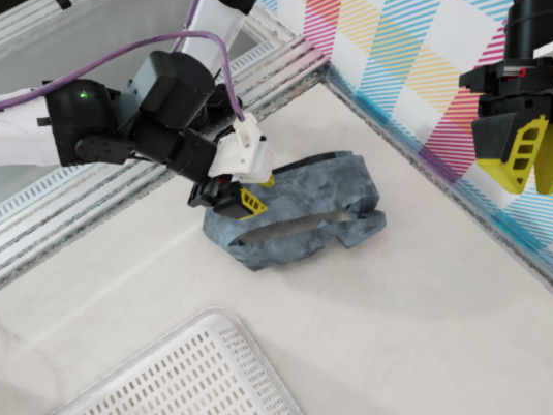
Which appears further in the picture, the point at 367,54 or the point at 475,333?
the point at 367,54

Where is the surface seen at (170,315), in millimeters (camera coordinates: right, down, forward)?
(-171, 170, 590)

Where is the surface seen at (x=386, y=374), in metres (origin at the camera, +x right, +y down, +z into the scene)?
(0.156, 0.243, 0.563)

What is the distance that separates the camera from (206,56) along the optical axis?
527 millimetres

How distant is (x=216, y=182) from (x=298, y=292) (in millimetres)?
245

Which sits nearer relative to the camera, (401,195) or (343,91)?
(401,195)

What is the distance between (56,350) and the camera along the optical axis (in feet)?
1.844

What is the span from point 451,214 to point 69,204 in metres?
0.671

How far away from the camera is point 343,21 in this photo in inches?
28.90

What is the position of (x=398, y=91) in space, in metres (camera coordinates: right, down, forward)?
(0.216, -0.208, 0.728)

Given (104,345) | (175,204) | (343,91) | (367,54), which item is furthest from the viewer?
(343,91)

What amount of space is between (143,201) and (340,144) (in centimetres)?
37.6

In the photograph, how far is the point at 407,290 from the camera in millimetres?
618

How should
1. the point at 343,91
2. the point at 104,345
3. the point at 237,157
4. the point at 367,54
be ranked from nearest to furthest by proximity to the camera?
the point at 237,157
the point at 104,345
the point at 367,54
the point at 343,91

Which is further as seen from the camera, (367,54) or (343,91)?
(343,91)

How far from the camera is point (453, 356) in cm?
57.7

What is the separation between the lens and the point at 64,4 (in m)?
0.875

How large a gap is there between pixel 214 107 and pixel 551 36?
1.804 feet

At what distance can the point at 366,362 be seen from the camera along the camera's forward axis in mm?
569

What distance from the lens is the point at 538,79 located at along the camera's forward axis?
0.288m

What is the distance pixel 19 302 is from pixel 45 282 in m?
0.050

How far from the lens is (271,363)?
56.4 centimetres

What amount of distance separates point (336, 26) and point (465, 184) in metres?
0.380
